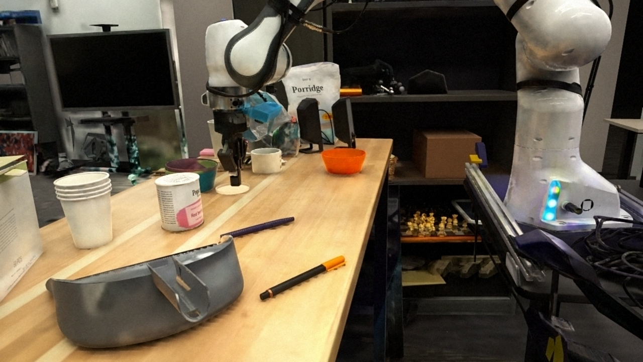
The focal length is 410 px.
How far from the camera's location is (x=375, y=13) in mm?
1934

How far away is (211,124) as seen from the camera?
3.984 feet

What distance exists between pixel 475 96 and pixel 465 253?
0.949m

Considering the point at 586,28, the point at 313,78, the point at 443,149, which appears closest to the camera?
the point at 586,28

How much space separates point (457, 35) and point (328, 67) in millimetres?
1088

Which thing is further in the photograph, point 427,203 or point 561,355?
point 427,203

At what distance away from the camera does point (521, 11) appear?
69.6cm

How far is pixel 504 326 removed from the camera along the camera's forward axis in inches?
80.23

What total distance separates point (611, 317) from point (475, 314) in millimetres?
1784

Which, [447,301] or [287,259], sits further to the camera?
[447,301]

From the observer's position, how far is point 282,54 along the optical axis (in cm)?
80.8

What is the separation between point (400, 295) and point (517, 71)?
1.182 m

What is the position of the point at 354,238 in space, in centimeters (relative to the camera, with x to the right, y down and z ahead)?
(5.5, 9.6, 68.8)

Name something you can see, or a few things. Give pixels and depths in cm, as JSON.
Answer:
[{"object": "black speaker", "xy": [343, 107], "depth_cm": 130.1}, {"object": "stacked white cups", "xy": [91, 221], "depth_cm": 66.2}, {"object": "grey dustpan", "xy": [145, 296], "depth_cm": 42.6}]

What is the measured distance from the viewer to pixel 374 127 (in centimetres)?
232.2

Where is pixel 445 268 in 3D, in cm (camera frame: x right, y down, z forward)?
(60.9, 42.9, 203.6)

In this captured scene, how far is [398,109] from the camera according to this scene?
2.291 m

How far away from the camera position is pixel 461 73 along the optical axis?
7.310 feet
